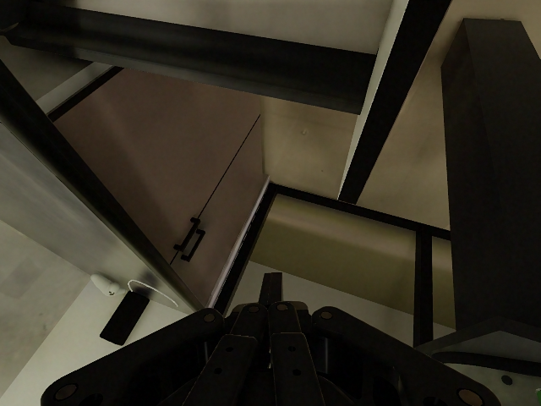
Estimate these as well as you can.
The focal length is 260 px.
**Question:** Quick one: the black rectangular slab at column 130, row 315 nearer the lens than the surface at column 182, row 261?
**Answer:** no

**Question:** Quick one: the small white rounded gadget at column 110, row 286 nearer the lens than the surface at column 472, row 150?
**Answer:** no

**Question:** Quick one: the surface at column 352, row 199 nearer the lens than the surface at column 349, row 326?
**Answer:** no

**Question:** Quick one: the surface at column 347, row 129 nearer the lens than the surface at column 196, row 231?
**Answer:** no

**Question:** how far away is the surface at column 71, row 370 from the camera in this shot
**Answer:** 955 mm

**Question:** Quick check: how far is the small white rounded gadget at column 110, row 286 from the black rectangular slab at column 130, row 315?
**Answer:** 137 mm

